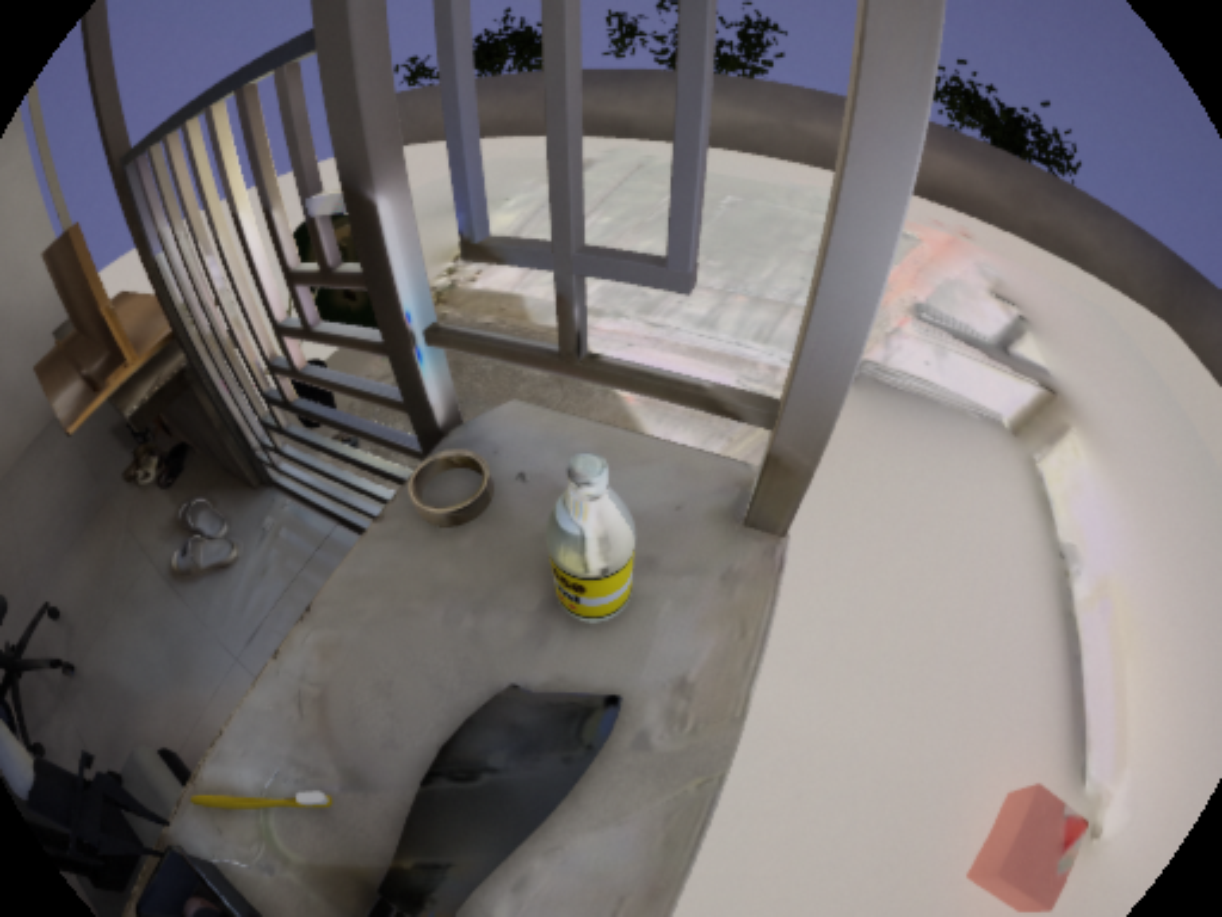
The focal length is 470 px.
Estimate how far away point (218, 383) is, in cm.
94.1
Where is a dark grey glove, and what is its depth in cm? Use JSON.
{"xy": [531, 746], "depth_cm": 31.7}
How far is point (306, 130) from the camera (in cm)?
38.2
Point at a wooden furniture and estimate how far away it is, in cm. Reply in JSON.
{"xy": [125, 345], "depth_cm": 69.2}
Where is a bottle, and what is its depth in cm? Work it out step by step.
Pixel: (602, 524)
Opposite edges: (548, 554), (634, 554)
Size in the image = 634 - 548 = 86 px
Actual size ≈ 6.5 cm
Depth = focal length · actual size / size in the image = 470 · 6.5 / 86 = 35.5 cm
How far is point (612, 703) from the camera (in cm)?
35.1
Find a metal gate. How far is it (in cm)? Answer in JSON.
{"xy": [247, 89], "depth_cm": 33.9}
